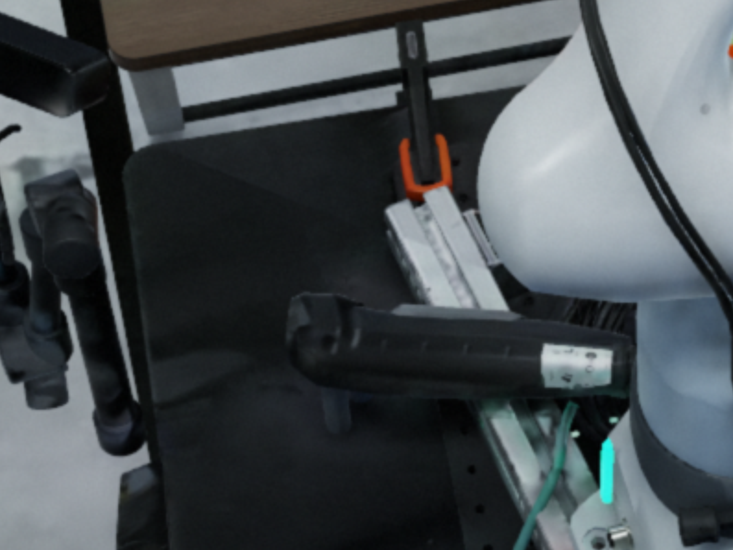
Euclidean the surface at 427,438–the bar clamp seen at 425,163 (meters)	0.17
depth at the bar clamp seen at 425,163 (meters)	2.41
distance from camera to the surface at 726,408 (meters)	2.04
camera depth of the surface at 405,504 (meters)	2.33
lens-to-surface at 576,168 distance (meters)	1.91
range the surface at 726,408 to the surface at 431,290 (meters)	0.34
